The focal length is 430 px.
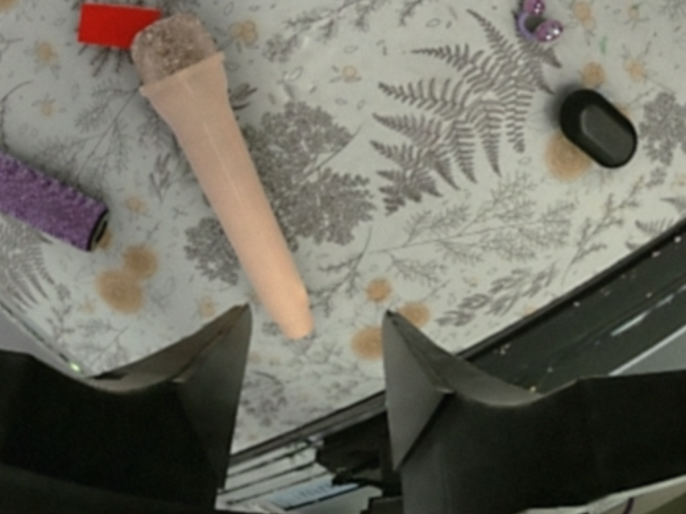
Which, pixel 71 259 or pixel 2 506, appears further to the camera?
pixel 71 259

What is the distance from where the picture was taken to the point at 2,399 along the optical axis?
1.24 inches

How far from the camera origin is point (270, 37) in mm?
230

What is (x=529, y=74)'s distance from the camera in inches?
9.47

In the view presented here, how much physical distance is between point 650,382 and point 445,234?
269 millimetres

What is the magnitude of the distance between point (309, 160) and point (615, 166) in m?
0.207

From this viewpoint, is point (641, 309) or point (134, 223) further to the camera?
point (641, 309)

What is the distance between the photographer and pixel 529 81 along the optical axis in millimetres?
243

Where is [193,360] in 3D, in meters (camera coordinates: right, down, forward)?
(-0.034, 0.023, 0.091)

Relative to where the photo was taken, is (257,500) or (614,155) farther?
(257,500)

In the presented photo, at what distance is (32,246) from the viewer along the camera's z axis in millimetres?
302

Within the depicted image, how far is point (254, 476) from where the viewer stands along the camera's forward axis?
1.595 ft

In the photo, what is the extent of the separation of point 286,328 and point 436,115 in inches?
7.15

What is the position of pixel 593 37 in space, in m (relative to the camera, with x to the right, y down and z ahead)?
(0.164, -0.144, 0.223)

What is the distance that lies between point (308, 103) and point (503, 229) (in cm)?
16.3

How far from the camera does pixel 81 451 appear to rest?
0.043m

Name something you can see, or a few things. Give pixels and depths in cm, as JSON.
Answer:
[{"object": "purple curved accessory", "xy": [533, 8], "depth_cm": 20.8}, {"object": "peach pink microphone", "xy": [167, 74], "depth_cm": 19.5}, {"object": "black charging case", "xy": [584, 106], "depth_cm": 22.8}]

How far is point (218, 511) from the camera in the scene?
0.087 feet
